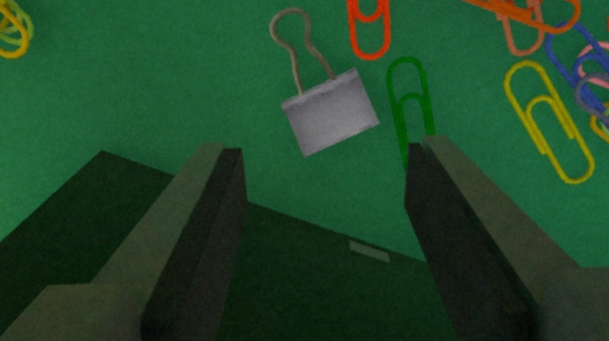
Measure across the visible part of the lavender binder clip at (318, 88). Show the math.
True span ≈ 2.7 cm
Edges: (283, 9), (342, 140)
Apparent span = √((342 - 283)² + (140 - 9)²) = 144 px
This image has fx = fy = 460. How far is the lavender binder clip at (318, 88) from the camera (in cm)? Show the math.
Distance from the camera = focal length · true span / apparent span = 460 · 2.7 / 144 = 8.6 cm
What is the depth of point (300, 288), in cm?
8.7
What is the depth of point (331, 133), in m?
0.093
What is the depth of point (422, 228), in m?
0.070
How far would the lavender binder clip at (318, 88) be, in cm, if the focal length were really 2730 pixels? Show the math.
Distance from the camera = focal length · true span / apparent span = 2730 · 2.7 / 144 = 51.2 cm
